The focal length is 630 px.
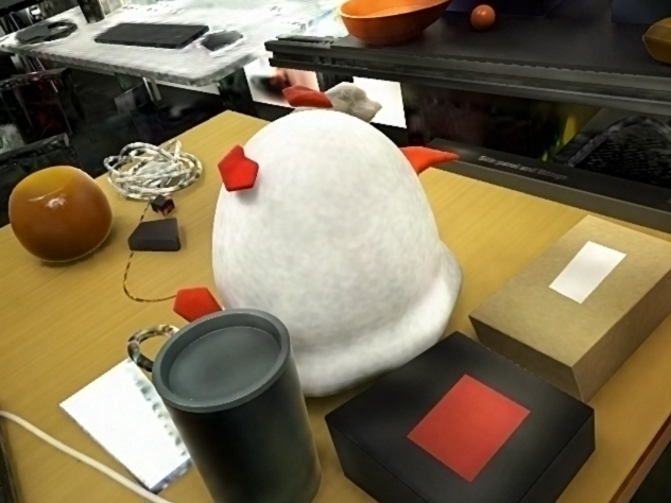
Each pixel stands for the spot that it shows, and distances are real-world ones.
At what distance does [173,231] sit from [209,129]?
0.976 ft

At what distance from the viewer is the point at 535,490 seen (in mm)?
354

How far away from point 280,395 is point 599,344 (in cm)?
22.2

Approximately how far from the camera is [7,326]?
0.64 m

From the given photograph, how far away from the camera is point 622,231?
0.51 m

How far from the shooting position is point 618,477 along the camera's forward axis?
0.39m

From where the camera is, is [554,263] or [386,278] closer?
[386,278]

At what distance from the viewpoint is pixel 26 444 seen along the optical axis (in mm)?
503

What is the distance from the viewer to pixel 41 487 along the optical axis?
46.4 cm

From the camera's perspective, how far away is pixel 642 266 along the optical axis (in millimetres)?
475

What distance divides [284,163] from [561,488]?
25.8cm

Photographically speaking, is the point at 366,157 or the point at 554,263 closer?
the point at 366,157

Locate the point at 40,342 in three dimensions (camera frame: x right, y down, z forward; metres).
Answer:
(-0.286, 0.088, 0.607)

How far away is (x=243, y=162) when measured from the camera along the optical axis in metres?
0.40

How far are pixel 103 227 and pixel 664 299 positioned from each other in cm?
56.6

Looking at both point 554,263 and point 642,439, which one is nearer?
point 642,439

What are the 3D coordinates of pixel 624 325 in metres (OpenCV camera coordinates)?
(0.202, 0.051, 0.441)

